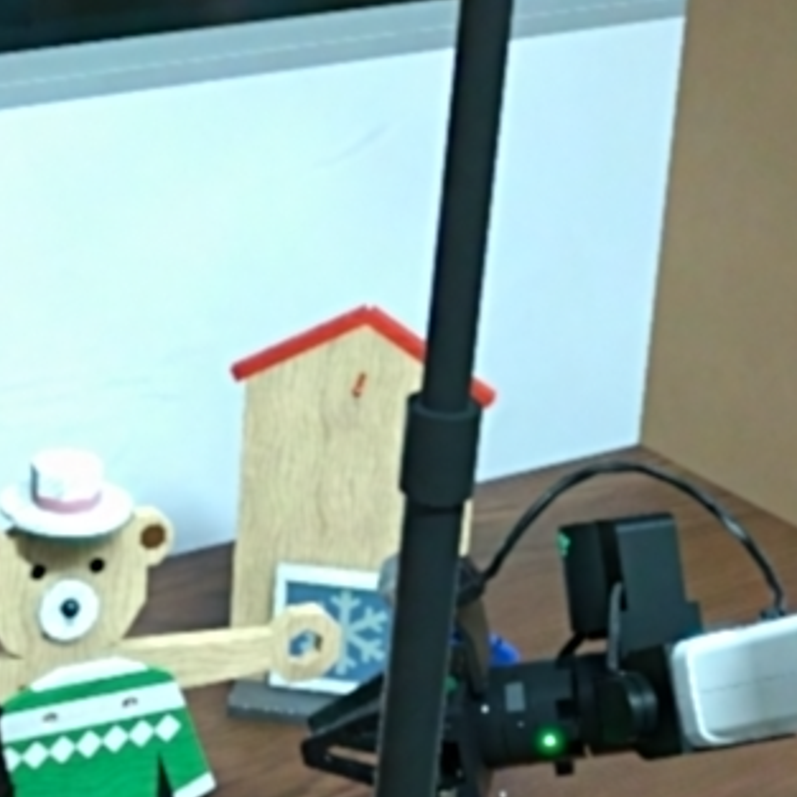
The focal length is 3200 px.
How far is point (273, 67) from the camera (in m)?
2.236
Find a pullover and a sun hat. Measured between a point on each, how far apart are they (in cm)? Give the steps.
Pullover: at (105, 777), depth ~ 176.8 cm
Sun hat: at (64, 485), depth ~ 172.0 cm
Gap across the image ~ 16.2 cm
Depth gap = 176.8 - 172.0 = 4.8 cm
Total distance = sqrt(gap across the image**2 + depth gap**2) = sqrt(16.2**2 + 4.8**2) = 16.9 cm
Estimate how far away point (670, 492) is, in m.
2.519
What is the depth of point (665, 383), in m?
2.562
